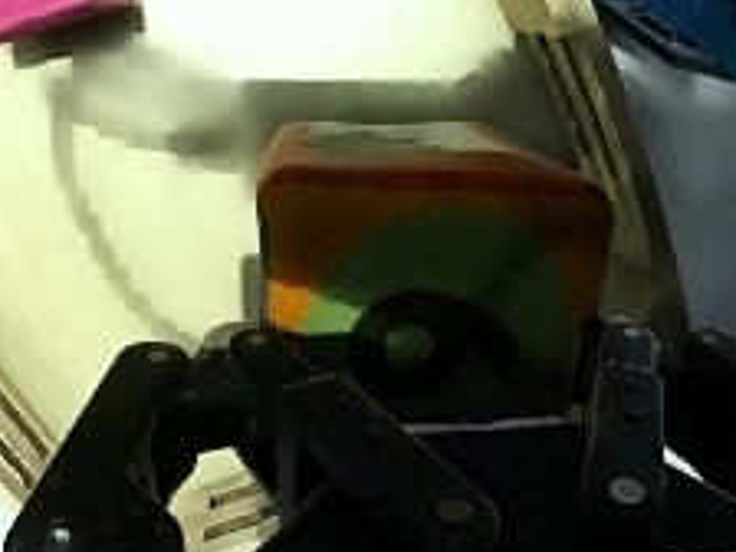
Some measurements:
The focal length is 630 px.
Give an estimate of the distance between the spot at (221, 527) and the spot at (149, 353). (Unit: millimetres) 181
How much distance separates the camera from the spot at (221, 527), in millimetres? 262
Quick sanity check: the spot at (149, 353) more than 220 mm out from the camera? No.
